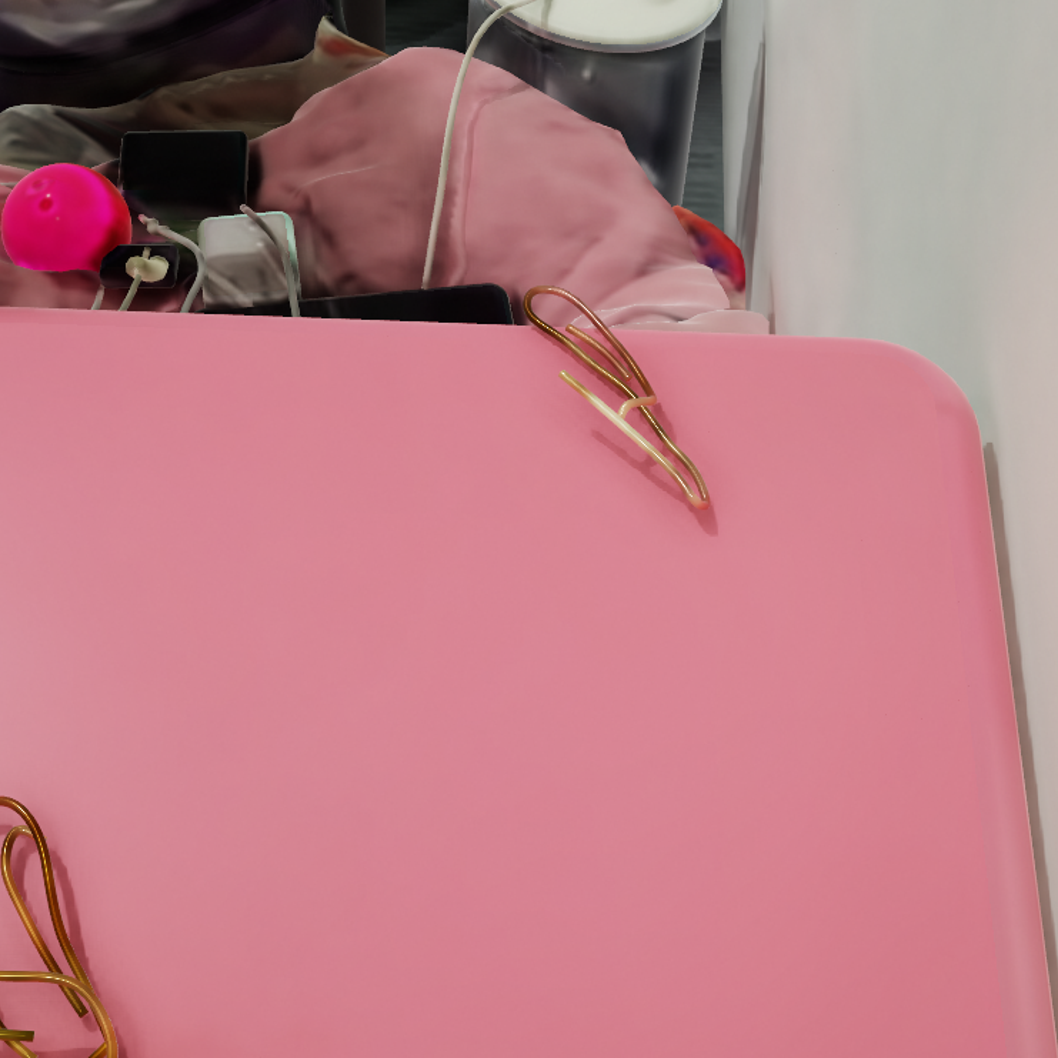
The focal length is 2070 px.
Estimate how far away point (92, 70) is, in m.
1.047
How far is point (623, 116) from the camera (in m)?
1.059
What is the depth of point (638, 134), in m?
1.073
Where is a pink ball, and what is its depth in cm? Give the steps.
Location: (94, 223)
Edges: (1, 215), (131, 219)
Span in the image = sqrt((131 - 1)**2 + (219 - 215)**2) = 130 px
True span ~ 5.4 cm
Distance from the camera = focal length * true span / span in the image = 2070 * 5.4 / 130 = 86.0 cm
